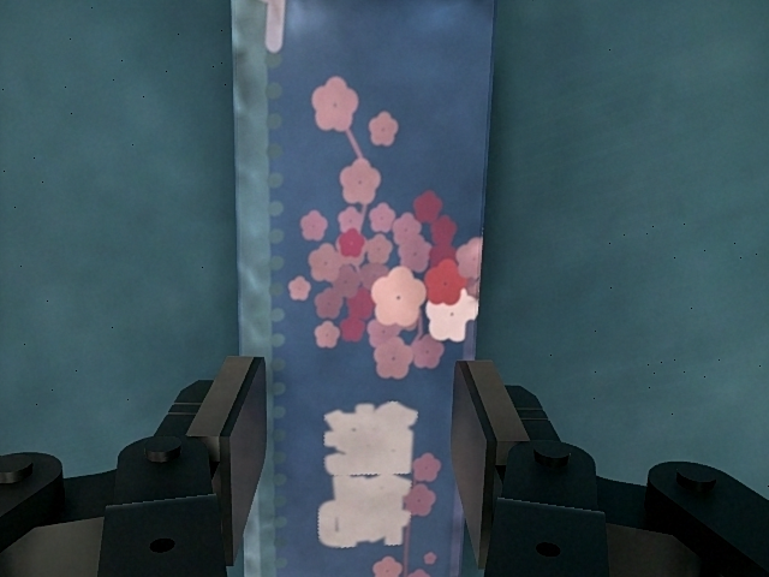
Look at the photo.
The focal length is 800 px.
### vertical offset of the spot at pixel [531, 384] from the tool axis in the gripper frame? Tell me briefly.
Move 16 millimetres down.

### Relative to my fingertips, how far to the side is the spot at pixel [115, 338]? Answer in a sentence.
The side-to-side move that centers the gripper on the spot at pixel [115, 338] is 62 millimetres left.

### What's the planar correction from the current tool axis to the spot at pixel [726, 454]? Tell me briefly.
The gripper should go 98 millimetres right and 38 millimetres down.

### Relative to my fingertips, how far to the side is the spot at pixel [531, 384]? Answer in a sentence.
The side-to-side move that centers the gripper on the spot at pixel [531, 384] is 44 millimetres right.

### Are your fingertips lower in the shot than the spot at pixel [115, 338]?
Yes.

